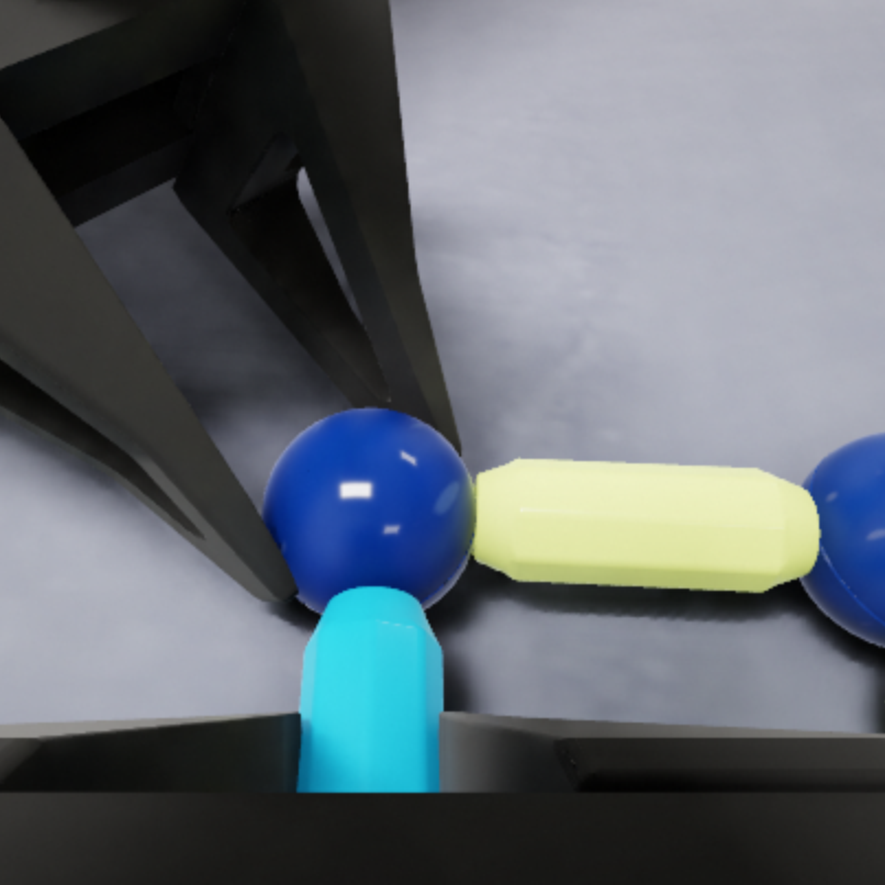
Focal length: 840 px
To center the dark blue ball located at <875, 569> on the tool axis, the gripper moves 7 centimeters right and 2 centimeters up.
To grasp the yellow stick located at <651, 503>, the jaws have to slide right.
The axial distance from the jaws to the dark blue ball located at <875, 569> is 1 centimeter.
